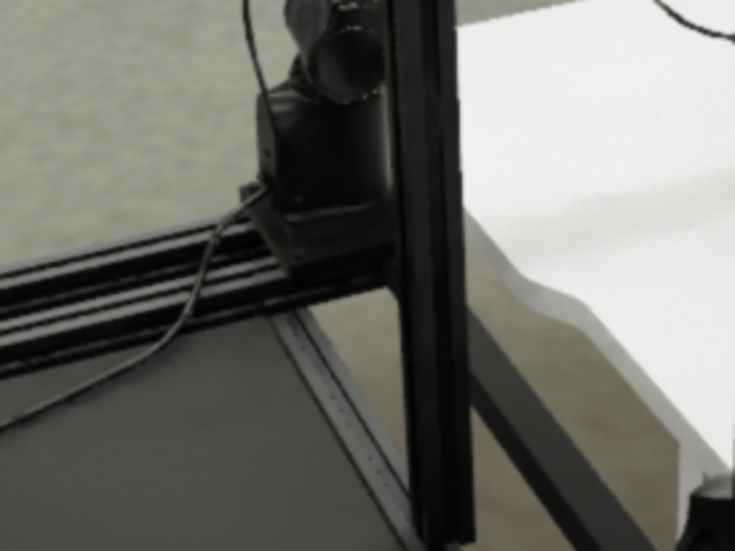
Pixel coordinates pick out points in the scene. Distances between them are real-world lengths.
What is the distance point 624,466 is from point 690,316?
3.556 ft

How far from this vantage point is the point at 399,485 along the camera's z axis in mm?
1235

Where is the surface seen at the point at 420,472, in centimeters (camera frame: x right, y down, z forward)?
(3.1, 11.4, 114.4)

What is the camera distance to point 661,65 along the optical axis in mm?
1654

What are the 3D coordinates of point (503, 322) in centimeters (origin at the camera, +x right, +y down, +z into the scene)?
(18.4, 6.3, 267.3)

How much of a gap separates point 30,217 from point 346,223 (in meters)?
1.662

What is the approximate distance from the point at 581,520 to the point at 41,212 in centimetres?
196.0

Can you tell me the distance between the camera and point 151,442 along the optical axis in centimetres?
126.6

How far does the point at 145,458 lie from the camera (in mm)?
1252

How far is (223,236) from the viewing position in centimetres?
143.1

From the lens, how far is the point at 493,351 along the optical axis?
1.291 m

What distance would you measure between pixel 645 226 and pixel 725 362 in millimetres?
176

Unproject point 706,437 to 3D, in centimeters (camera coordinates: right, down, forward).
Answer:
(20.9, 9.9, 123.0)

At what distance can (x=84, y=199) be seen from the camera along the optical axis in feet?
9.894

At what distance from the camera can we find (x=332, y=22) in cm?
129.8

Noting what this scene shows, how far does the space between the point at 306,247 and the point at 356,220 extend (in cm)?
4.2

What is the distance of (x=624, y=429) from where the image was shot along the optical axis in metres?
2.463
